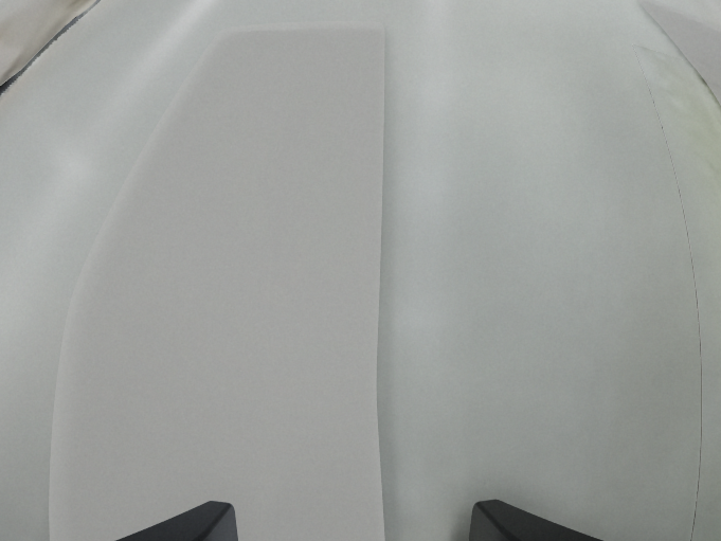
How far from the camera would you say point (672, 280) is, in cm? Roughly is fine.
9 centimeters

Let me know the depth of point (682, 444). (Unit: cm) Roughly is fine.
7 centimeters

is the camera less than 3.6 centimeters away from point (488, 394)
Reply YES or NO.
NO

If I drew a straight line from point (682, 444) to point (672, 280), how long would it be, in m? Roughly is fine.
0.04 meters

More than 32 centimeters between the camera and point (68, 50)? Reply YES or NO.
NO

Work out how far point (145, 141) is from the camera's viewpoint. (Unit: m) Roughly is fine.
0.11 meters

